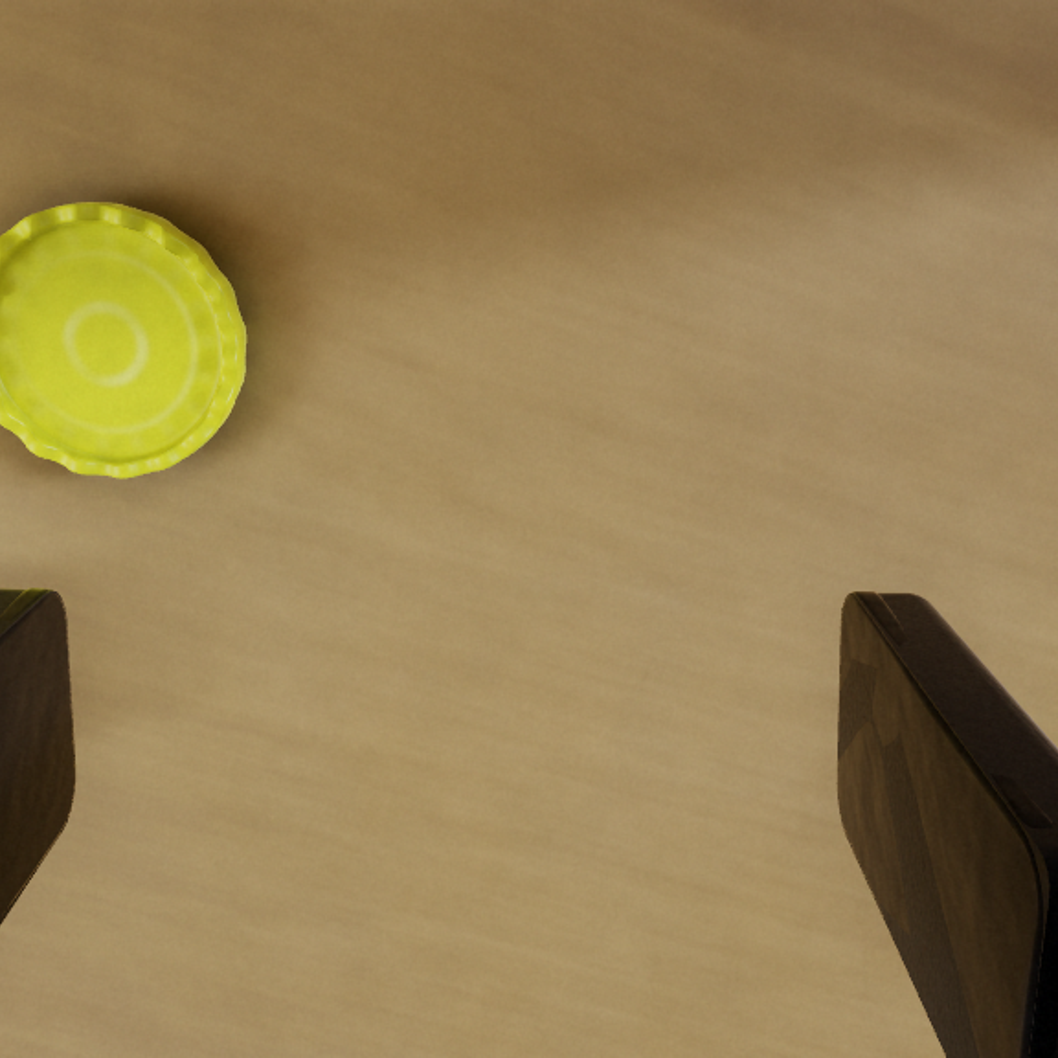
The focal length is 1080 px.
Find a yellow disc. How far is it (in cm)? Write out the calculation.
Location: (100, 348)
Edge pixels: (19, 222), (188, 455)
Size in the image = sqrt((188 - 19)^2 + (455 - 222)^2) = 288 px
Real size: about 3.2 cm
Distance from the camera = focal length * real size / size in the image = 1080 * 3.2 / 288 = 12.0 cm
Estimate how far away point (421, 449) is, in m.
0.136
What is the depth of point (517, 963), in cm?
16.2
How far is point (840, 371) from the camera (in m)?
0.133
